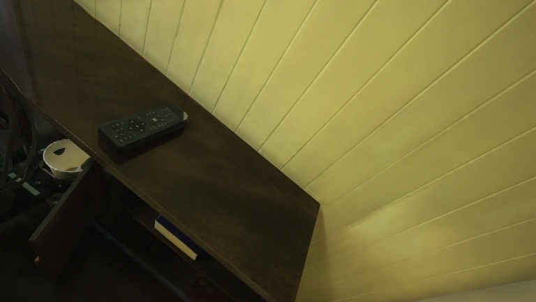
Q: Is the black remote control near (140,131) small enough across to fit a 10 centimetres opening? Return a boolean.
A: true
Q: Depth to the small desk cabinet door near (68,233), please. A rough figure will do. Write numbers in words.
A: thirty-six centimetres
